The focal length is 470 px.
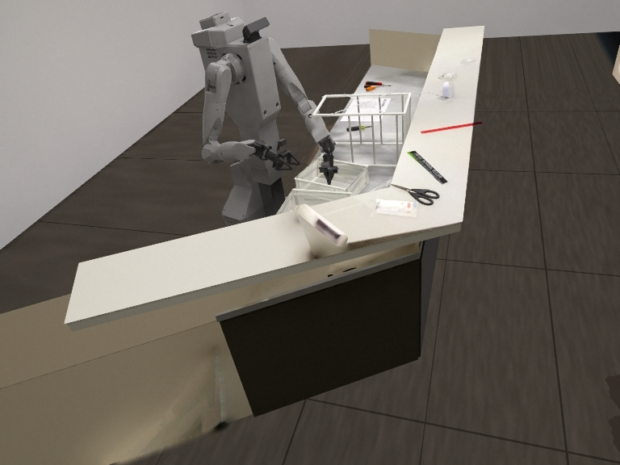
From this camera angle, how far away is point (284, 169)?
2.26 m

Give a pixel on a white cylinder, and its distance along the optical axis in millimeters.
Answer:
[322, 224], 1711 millimeters

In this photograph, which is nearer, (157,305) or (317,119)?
(157,305)

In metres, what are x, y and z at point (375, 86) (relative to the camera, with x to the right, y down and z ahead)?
(0.527, -1.167, 3.728)

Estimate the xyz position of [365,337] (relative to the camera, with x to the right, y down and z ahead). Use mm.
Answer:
(269, 509, 2268)

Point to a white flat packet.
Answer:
[399,207]

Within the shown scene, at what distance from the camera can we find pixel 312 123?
2702 mm

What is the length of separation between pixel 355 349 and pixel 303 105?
1.48 metres

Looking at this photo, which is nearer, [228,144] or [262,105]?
[228,144]

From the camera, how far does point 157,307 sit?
160.1 centimetres

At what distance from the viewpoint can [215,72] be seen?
246.3cm

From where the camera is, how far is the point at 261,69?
259.2cm

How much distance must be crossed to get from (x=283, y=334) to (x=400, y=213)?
773 millimetres

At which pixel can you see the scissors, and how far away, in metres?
(414, 192), 1.874 metres

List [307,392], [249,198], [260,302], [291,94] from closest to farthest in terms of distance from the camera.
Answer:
[260,302]
[307,392]
[291,94]
[249,198]

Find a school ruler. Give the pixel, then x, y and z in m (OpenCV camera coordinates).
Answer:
[441, 179], at (0.547, -0.219, 1.927)

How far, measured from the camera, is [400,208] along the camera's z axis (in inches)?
70.83

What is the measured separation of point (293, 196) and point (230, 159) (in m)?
0.39

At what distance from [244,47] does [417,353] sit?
1.87 meters

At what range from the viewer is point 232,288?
163.0 cm

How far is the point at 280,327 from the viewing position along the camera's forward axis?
2060mm
